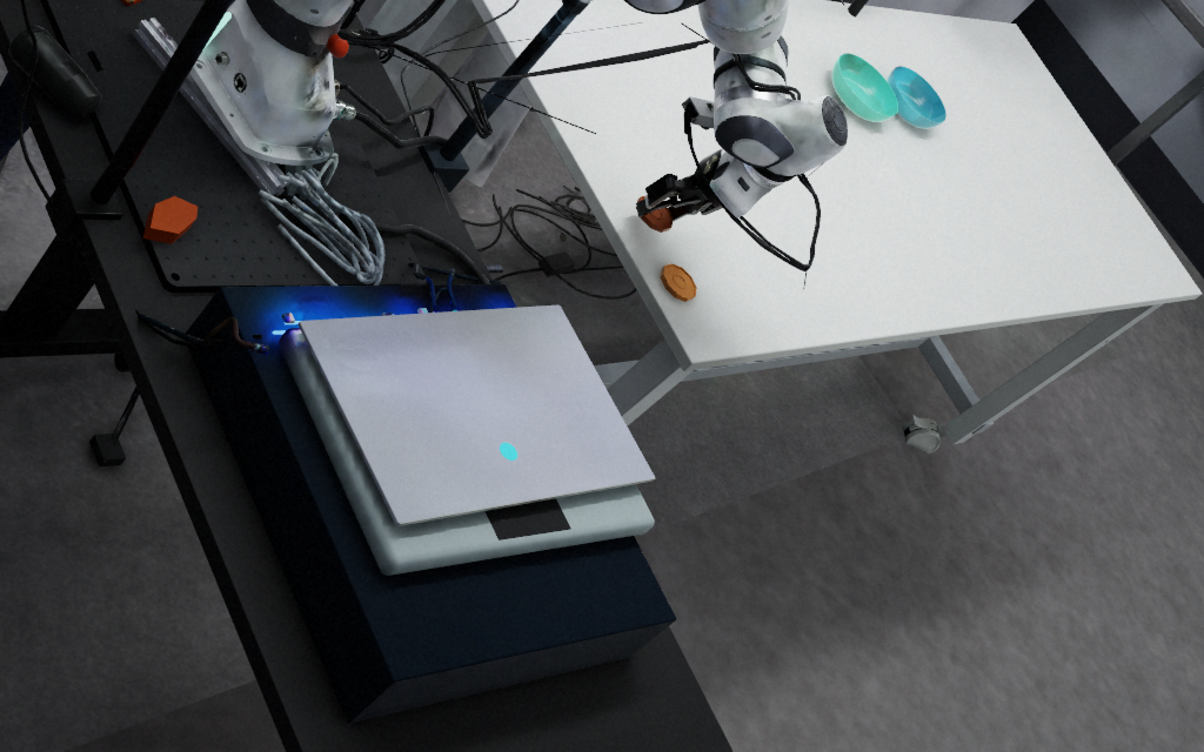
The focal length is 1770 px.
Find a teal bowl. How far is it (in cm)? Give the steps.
Position in the image: (915, 88)
Edge pixels: (891, 72), (937, 126)
Size in the image = sqrt((937 - 891)^2 + (126 - 72)^2) = 71 px
Actual size: about 13.4 cm
Distance = focal length * actual size / size in the image = 1770 * 13.4 / 71 = 334.1 cm
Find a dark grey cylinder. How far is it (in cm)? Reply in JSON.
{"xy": [49, 67], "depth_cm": 201.5}
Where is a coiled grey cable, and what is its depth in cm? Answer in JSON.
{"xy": [318, 195], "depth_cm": 216.3}
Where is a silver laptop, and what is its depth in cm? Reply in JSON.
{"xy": [407, 397], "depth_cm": 190.2}
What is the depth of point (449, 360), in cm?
198.0
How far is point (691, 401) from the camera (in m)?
3.773
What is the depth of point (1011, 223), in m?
3.425
